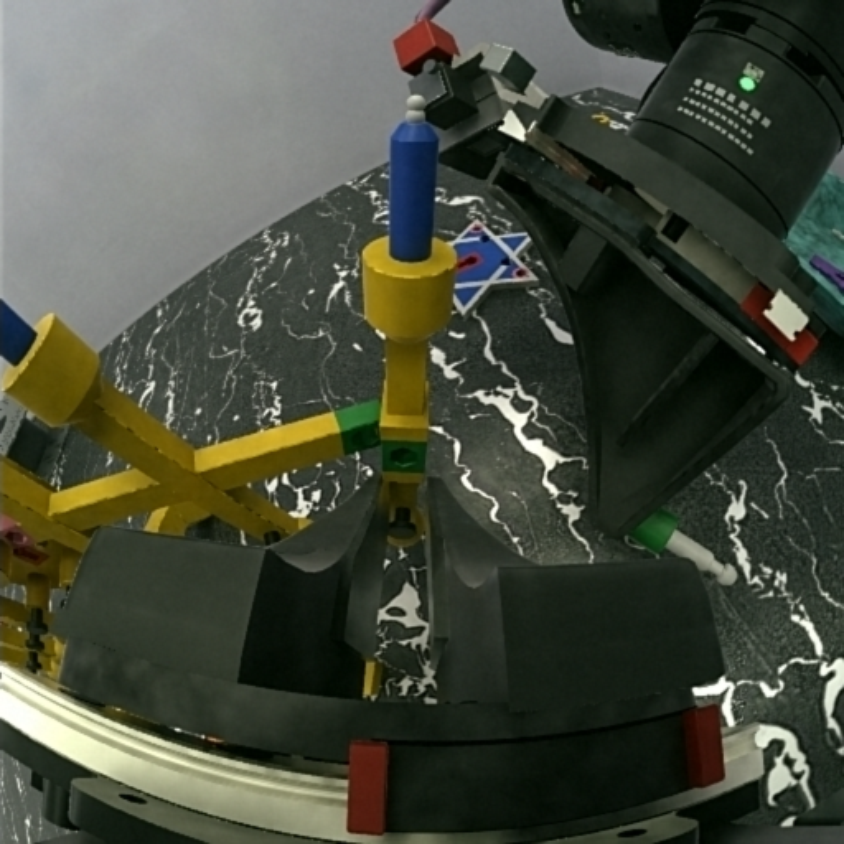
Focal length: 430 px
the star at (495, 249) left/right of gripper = right
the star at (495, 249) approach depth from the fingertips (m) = 0.203
